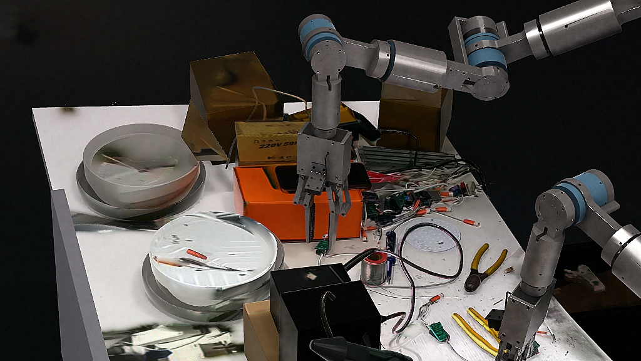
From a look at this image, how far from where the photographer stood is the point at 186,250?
2588mm

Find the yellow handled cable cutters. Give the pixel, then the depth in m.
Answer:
[469,287], 2.639 m

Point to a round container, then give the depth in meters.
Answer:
[196, 271], 2.542 meters

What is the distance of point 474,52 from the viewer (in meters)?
2.653

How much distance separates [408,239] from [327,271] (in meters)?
0.401

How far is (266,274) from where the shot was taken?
2.538 metres

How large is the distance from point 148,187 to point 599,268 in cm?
114.6

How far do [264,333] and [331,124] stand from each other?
1.236ft

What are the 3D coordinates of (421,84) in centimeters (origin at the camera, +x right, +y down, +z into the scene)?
(16.5, -15.7, 257.7)

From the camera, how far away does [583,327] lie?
10.539 ft

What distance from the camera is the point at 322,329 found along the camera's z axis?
220.7cm

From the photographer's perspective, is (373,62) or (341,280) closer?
(341,280)

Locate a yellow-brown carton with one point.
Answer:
(278, 146)

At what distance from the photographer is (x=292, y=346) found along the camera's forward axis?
2.238 metres

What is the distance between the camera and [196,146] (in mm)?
2804

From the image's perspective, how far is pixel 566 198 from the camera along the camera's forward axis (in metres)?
2.148

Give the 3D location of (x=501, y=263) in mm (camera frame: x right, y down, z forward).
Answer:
(311, 143, 2711)

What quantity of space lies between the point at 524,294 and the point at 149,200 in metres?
0.813

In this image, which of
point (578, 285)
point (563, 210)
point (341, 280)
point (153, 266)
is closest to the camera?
point (563, 210)

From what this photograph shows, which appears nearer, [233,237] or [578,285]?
[233,237]
